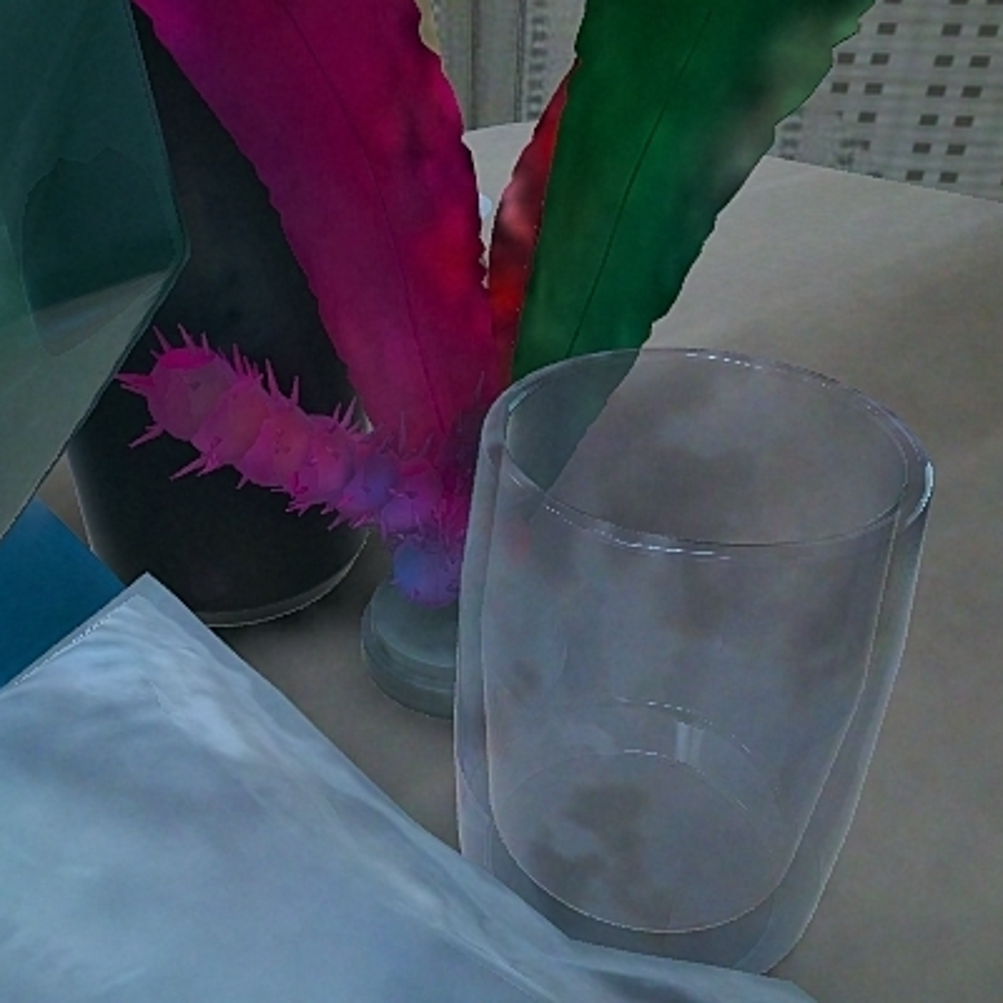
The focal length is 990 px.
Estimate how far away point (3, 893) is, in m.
0.070
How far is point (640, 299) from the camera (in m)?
0.129
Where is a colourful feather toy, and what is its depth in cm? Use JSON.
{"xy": [359, 174], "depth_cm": 14.5}
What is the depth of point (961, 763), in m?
0.160
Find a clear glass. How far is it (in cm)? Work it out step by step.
Position in the image: (610, 791)
Edges: (458, 611), (892, 690)
Apparent span = √((892 - 458)² + (690 - 611)²) = 441 px
Actual span ≈ 4.7 cm
Distance = focal length · actual span / apparent span = 990 · 4.7 / 441 = 10.6 cm
